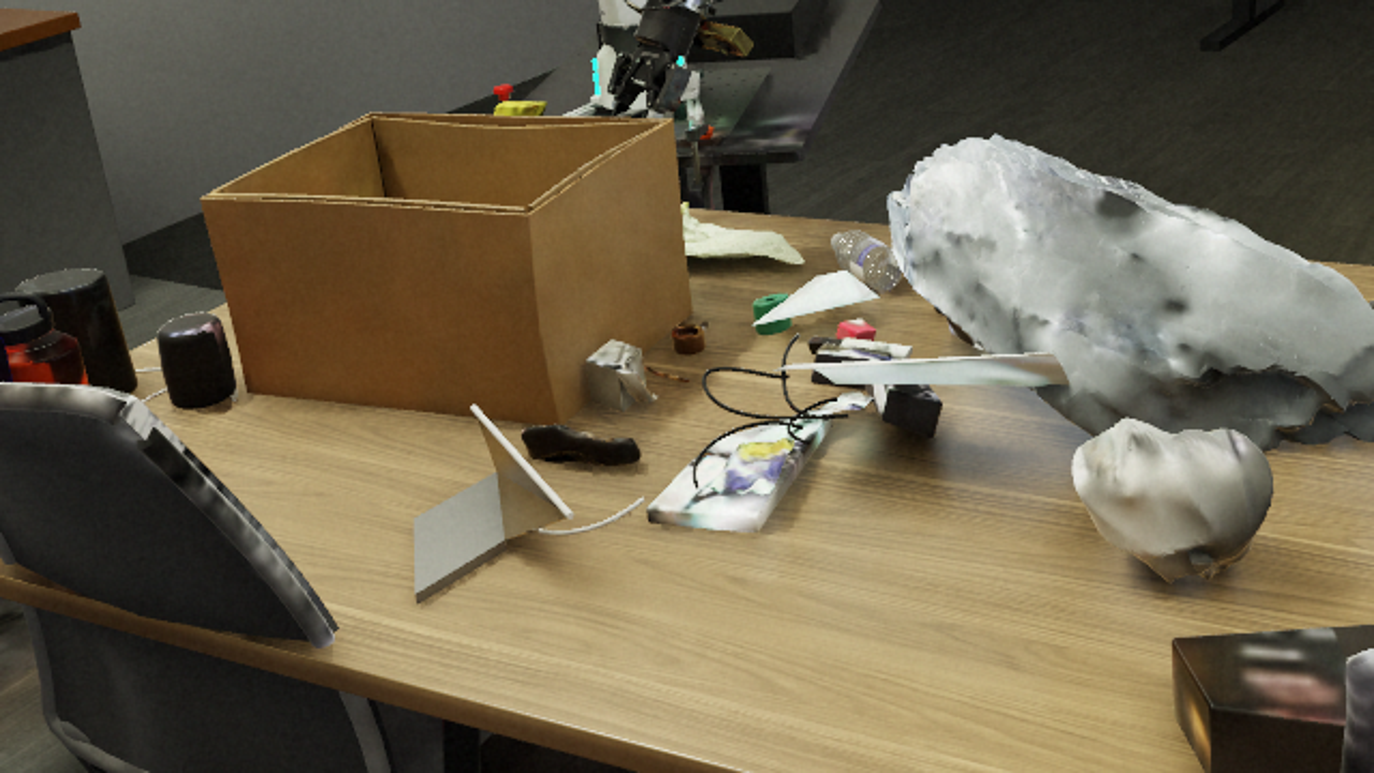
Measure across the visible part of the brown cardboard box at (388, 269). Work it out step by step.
Real size ≈ 58.1 cm
Edges: (218, 269), (686, 269)
Size in pixels = 686 - 218 = 468 px
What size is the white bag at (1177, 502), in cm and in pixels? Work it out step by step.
Real size ≈ 16.3 cm
Edges: (1078, 492), (1266, 512)
Size in pixels = sqrt((1266 - 1078)^2 + (512 - 492)^2) = 189 px
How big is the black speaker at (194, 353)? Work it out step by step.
Real size ≈ 12.2 cm
Edges: (186, 313), (205, 407)
Size in pixels = sqrt((205 - 186)^2 + (407 - 313)^2) = 96 px
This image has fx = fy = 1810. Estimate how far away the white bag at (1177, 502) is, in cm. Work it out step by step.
Distance = focal length * real size / size in pixels = 1810 * 16.3 / 189 = 156.1 cm
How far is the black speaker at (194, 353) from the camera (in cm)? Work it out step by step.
Distance = focal length * real size / size in pixels = 1810 * 12.2 / 96 = 230.0 cm
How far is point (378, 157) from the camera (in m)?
2.501
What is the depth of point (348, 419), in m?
2.183
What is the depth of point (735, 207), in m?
3.868
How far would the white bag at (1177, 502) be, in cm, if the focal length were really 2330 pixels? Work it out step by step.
Distance = focal length * real size / size in pixels = 2330 * 16.3 / 189 = 200.9 cm
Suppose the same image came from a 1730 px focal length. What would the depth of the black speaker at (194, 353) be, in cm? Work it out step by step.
Distance = focal length * real size / size in pixels = 1730 * 12.2 / 96 = 219.9 cm
